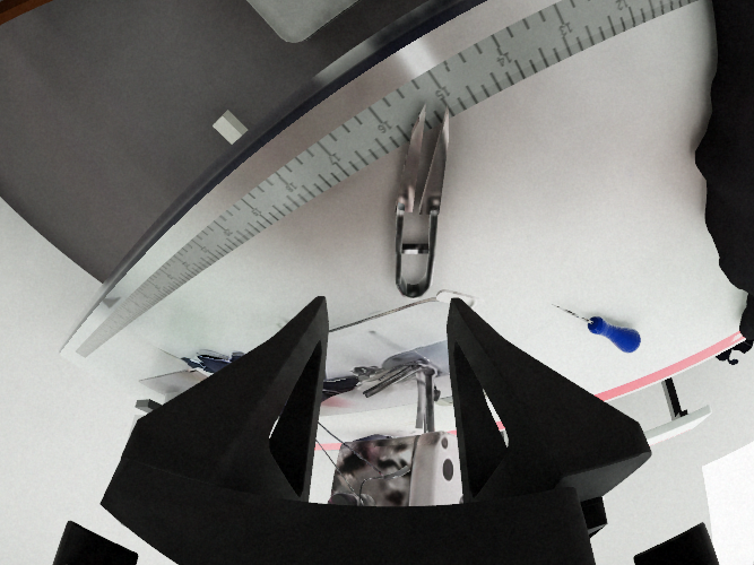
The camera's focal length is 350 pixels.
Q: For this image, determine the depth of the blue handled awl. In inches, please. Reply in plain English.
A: Close to 8.9 in.
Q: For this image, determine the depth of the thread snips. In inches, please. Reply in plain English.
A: Close to 5.8 in.
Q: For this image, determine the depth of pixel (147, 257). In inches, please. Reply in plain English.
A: Close to 7.5 in.
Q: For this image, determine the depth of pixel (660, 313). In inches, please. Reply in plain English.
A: Close to 9.0 in.
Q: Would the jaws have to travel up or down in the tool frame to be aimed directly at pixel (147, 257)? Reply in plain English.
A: The gripper should go down.
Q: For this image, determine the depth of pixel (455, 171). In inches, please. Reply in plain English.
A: Close to 5.6 in.
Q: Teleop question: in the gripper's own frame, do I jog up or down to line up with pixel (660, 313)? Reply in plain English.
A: Go down.
